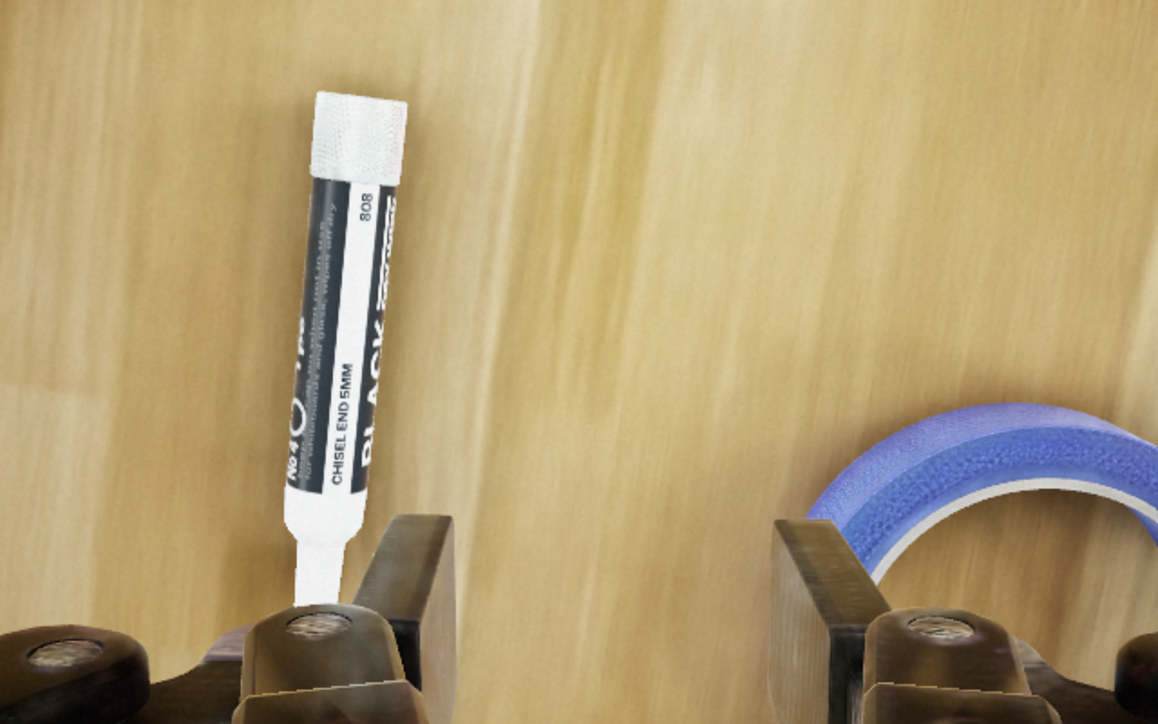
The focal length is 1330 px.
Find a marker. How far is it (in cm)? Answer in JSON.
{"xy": [341, 371], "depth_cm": 26.9}
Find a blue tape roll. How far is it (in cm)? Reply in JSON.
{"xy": [970, 449], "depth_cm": 26.4}
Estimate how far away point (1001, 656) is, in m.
0.10
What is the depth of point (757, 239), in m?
0.28
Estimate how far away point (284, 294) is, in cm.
28.4
